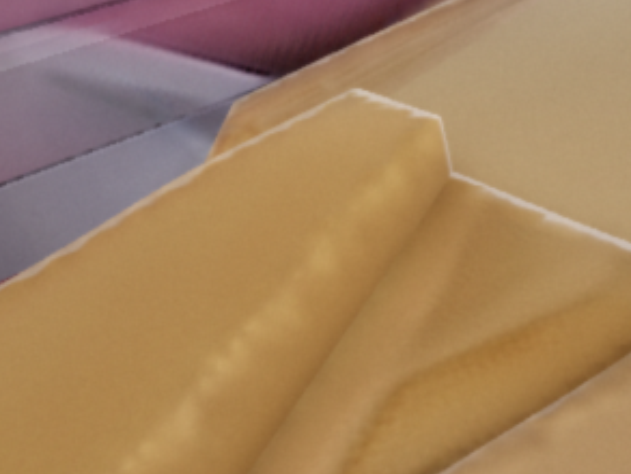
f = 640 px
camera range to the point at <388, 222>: 193 mm
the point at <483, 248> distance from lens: 194 mm
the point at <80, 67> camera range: 374 mm
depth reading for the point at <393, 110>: 255 mm
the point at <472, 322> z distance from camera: 166 mm
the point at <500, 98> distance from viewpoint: 298 mm
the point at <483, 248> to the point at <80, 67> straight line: 274 mm
